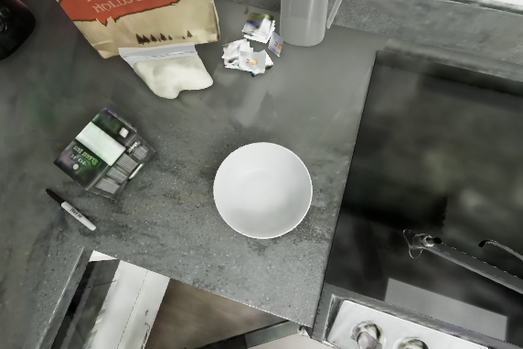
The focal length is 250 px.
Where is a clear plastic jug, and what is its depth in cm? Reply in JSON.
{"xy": [296, 24], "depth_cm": 51.2}
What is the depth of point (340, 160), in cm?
50.8
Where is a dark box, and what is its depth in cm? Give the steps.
Location: (95, 169)
Edge pixels: (80, 184), (131, 124)
Span in pixels = √((131 - 80)² + (184 - 124)²) = 79 px
True span ≈ 13.5 cm
Distance = focal length · true span / span in pixels = 250 · 13.5 / 79 = 42.7 cm
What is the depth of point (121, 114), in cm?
55.5
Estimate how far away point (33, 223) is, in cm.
50.5
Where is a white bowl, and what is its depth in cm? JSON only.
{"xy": [257, 191], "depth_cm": 49.8}
